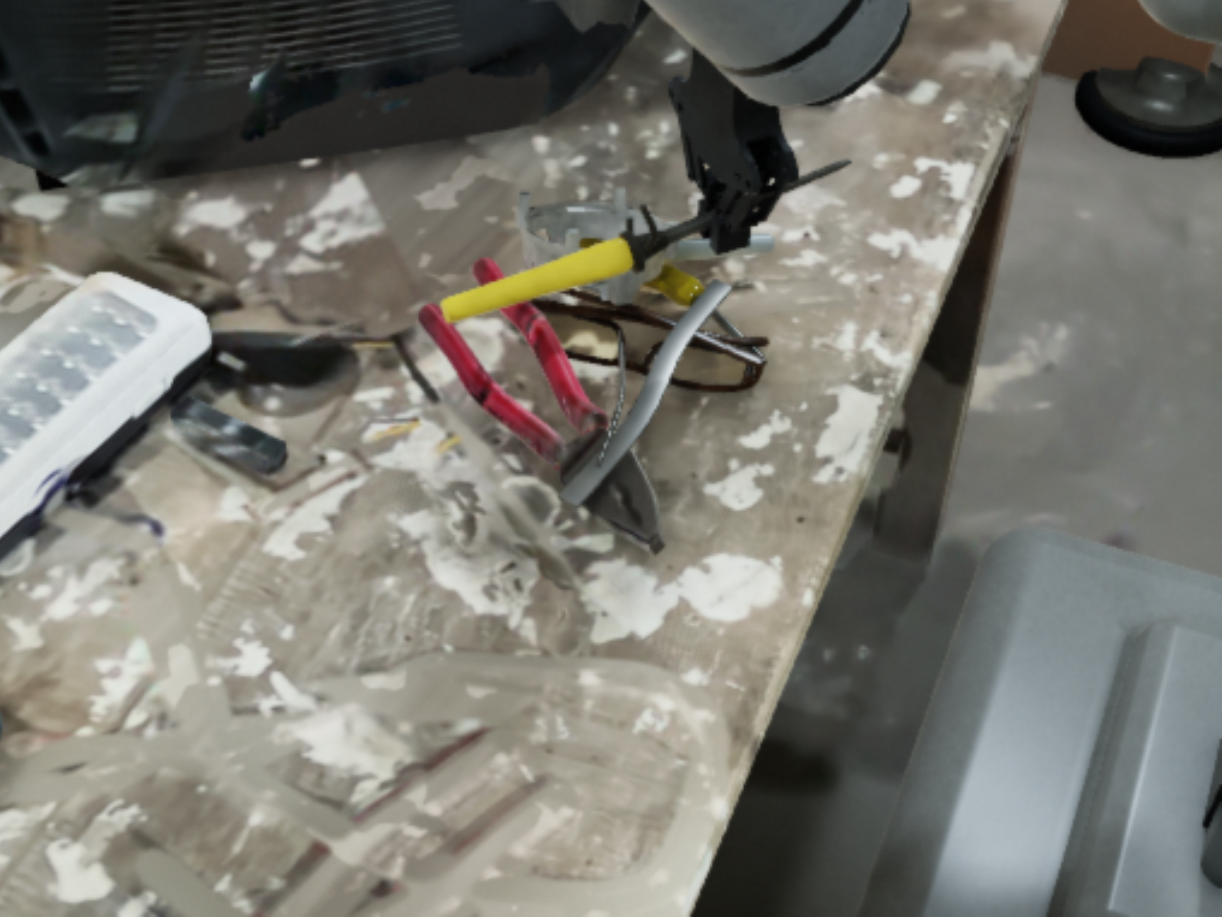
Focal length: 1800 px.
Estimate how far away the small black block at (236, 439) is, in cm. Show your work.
Physical span ≈ 6.7 cm
Opposite edges: (173, 409), (285, 463)
Span in pixels = sqrt((285 - 173)^2 + (463 - 409)^2) = 124 px
Depth = focal length * physical span / span in pixels = 1800 * 6.7 / 124 = 97.3 cm
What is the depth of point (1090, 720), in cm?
131.4
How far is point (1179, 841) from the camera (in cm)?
119.6
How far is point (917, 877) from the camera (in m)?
1.23
